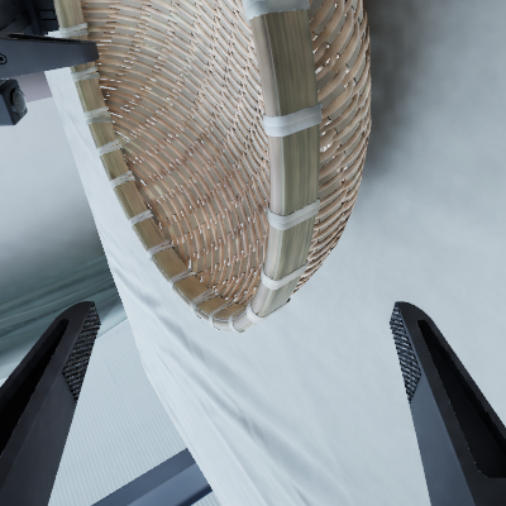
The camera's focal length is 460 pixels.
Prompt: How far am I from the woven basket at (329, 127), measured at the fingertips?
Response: 7.0 centimeters

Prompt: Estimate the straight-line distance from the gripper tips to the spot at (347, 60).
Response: 9.0 centimeters

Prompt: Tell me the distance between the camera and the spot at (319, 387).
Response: 39.6 centimeters

